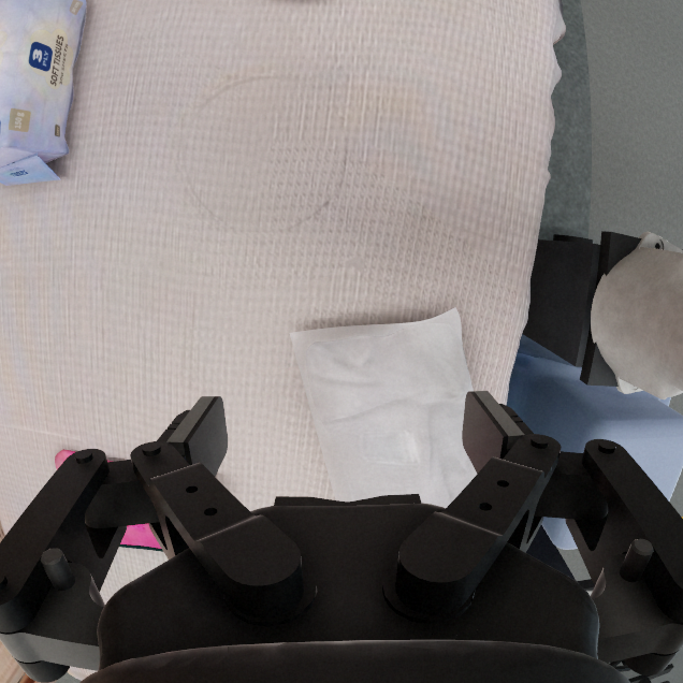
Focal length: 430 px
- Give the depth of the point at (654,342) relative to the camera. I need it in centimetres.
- 31.8 centimetres
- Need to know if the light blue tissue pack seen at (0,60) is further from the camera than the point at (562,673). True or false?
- true
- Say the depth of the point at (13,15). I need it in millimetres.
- 238 millimetres
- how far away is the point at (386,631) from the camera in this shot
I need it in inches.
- 2.0 inches
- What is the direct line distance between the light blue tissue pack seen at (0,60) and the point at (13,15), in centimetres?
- 5.3 centimetres
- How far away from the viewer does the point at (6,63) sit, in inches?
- 9.9 inches
